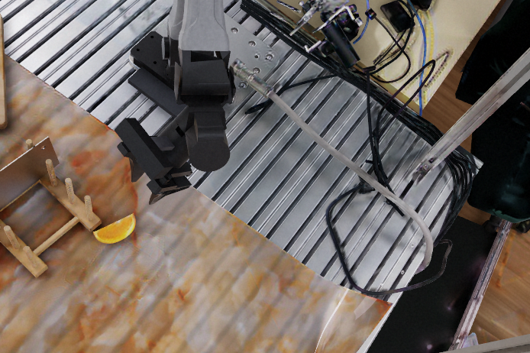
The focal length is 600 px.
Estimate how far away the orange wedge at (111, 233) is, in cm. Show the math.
True span ≈ 6.8 cm
Edges: (97, 240), (135, 222)
Apparent span = sqrt((135 - 97)^2 + (240 - 222)^2) = 42 px
Depth = focal length * true span / apparent span = 600 * 6.8 / 42 = 97.1 cm
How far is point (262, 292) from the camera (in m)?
1.059
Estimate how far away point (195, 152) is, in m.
0.825
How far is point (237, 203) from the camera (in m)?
1.123
